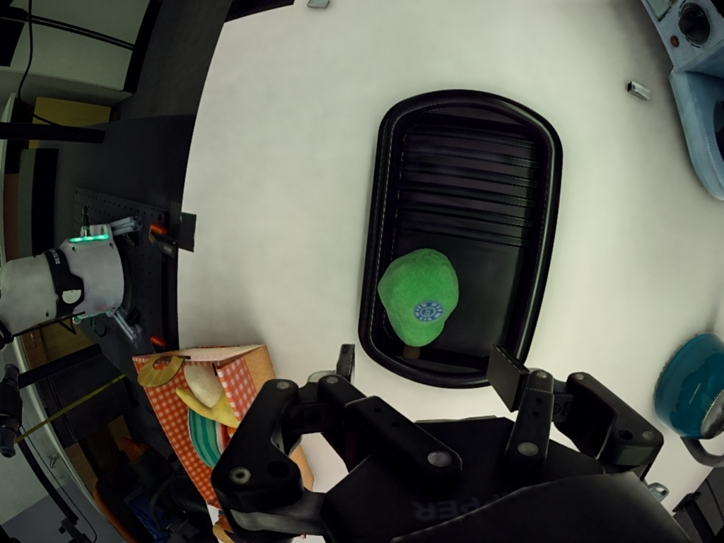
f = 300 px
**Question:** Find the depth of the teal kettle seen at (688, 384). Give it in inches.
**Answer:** about 6.4 inches

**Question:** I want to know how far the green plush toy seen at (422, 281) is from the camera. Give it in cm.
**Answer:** about 21.1 centimeters

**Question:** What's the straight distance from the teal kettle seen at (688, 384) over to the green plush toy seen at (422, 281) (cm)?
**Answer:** about 30.8 centimeters

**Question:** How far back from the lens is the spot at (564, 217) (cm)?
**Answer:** about 22.5 centimeters

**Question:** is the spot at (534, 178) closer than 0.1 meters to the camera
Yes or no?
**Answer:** no

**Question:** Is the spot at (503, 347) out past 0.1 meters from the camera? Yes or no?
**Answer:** yes

